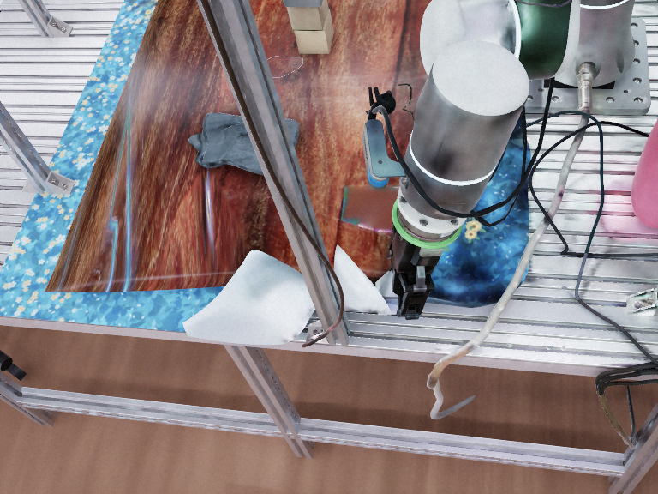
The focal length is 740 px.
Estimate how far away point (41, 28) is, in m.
1.59
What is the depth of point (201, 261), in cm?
123.9
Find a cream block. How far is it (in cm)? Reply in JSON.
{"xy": [299, 17], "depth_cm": 138.2}
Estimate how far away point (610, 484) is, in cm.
166.5
